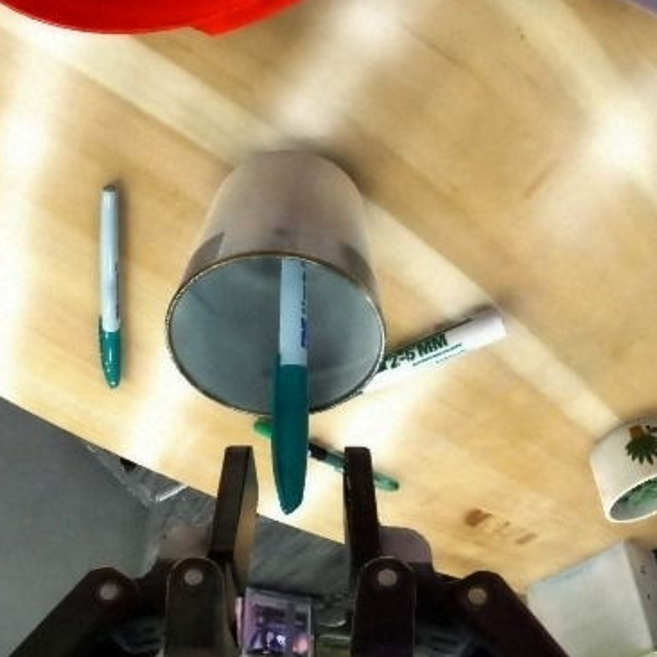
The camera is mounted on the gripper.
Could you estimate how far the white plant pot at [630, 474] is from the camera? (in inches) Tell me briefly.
Around 12.9 in.
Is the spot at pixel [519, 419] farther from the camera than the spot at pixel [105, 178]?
yes
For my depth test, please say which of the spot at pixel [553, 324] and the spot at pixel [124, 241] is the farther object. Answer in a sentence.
I think the spot at pixel [553, 324].
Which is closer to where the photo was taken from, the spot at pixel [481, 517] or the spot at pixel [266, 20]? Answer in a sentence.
The spot at pixel [266, 20] is in front.
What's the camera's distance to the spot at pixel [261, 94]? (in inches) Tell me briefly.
About 8.0 in.
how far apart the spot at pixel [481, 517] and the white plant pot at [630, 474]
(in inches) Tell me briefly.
Close to 6.5 in.
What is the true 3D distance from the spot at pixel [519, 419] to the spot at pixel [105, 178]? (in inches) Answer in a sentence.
It comes to 12.3 in.
